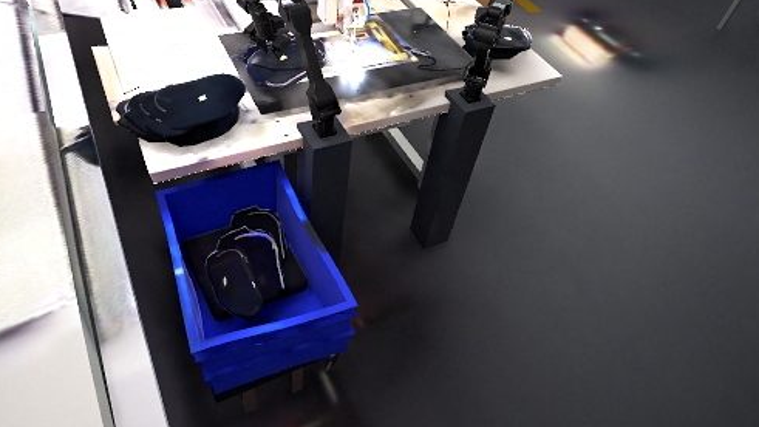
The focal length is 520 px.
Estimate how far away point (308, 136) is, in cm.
170.1
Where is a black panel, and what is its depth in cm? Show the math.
Pixel: (238, 286)
Edges: (213, 292), (255, 277)
Apparent size = sqrt((255 - 213)^2 + (292 - 277)^2) = 45 px
Real size: about 14.1 cm
Depth = focal length * real size / apparent size = 520 * 14.1 / 45 = 162.9 cm
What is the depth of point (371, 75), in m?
1.977
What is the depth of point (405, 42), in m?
2.162
